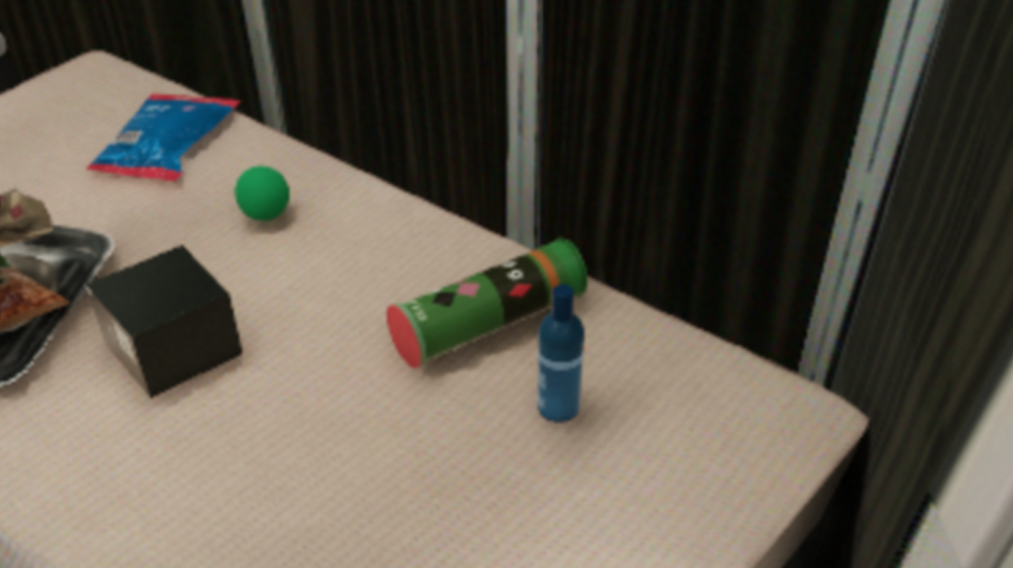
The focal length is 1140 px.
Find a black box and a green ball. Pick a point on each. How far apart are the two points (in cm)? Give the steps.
Black box: at (162, 296), depth ≈ 112.8 cm
Green ball: at (271, 193), depth ≈ 130.7 cm
Gap in the image plane ≈ 16.2 cm
Depth gap = 130.7 − 112.8 = 17.9 cm
Straight-line distance = √(gap in the image plane² + depth gap²) = √(16.2² + 17.9²) = 24.1 cm
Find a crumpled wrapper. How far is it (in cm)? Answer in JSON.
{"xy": [23, 215], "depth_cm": 119.1}
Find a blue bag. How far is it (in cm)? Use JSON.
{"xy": [137, 151], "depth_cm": 142.3}
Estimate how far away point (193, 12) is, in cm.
170.3
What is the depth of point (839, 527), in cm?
117.2
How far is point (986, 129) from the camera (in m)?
0.85
